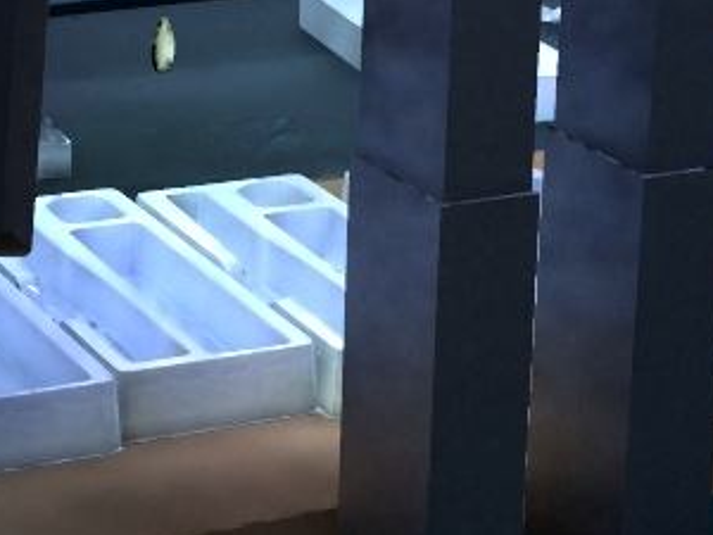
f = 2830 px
Between the spot at pixel (588, 34) and the spot at pixel (174, 257), the one closer to the camera is the spot at pixel (588, 34).
In this photo, of the spot at pixel (450, 384) and the spot at pixel (215, 93), the one closer to the camera is the spot at pixel (450, 384).
The spot at pixel (438, 277) sits 110.7 cm from the camera.
The spot at pixel (215, 93) lies at a distance from the spot at pixel (483, 372) of about 80.1 cm.
Measured from the camera, the spot at pixel (483, 372) is 113.2 cm away.
The spot at pixel (376, 165) appears at a camera distance of 114.5 cm.
